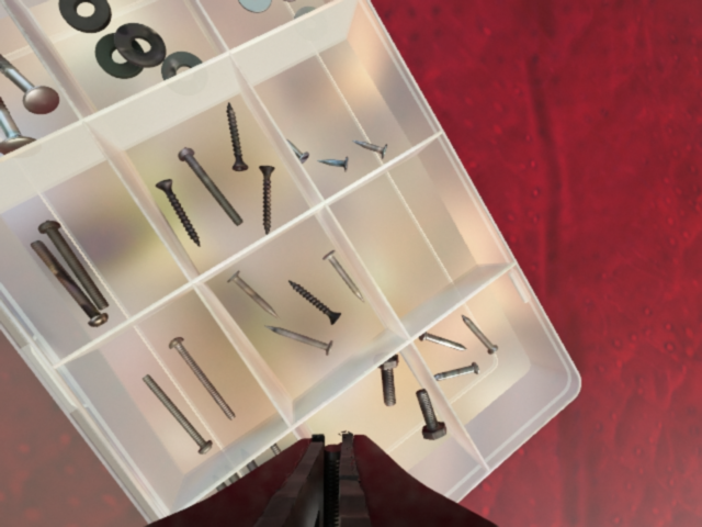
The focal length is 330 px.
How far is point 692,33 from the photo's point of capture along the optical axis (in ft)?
0.618

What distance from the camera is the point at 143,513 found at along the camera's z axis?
0.108 meters

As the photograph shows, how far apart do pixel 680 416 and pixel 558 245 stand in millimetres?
121

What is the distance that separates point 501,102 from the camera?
16.2 cm

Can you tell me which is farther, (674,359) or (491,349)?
(674,359)

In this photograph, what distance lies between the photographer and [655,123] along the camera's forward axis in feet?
0.596

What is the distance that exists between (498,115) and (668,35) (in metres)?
0.121

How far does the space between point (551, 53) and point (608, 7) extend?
47 millimetres

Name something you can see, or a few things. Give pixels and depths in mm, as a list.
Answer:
- carriage bolt [47,97]: 114 mm
- dark machine screw [64,277]: 117 mm
- long grey bolt [165,400]: 124 mm
- dark hex bolt [388,389]: 138 mm

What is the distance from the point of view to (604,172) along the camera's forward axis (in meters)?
0.174

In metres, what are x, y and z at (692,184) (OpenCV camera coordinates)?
(0.192, -0.044, 0.186)

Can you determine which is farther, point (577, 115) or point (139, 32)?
point (577, 115)

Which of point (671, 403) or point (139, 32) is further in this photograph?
point (671, 403)

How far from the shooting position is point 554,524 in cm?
16.4

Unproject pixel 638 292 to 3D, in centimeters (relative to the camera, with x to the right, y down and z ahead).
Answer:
(15.4, 1.6, 17.7)

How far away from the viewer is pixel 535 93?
0.166 m

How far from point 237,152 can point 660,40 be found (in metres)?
0.236

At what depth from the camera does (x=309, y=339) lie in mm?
134
